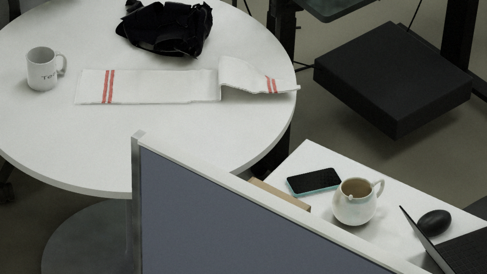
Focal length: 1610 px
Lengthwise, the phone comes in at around 0.5 feet.
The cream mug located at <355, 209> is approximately 0.4 feet in width.
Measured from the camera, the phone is 13.9 feet away.
